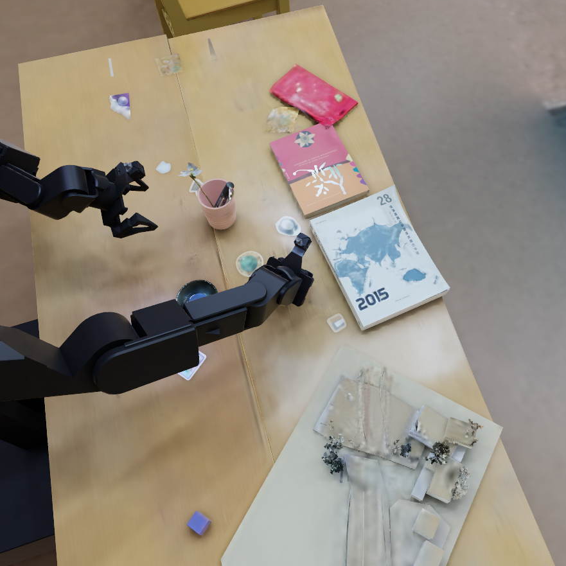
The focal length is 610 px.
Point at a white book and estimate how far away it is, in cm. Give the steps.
Position in the image: (365, 263)
Opposite edges: (335, 278), (418, 237)
Size in the image = √((418 − 335)² + (278 − 237)²) = 93 px
Physical size ≈ 20.6 cm
Depth = focal length × physical size ÷ size in the image = 610 × 20.6 ÷ 93 = 135.1 cm
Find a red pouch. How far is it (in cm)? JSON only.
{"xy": [302, 87], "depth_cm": 159.8}
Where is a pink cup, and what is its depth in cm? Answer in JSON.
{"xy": [224, 215], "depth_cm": 134.9}
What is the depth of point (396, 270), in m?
1.318
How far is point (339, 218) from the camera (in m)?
1.382
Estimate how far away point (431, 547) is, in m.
1.048
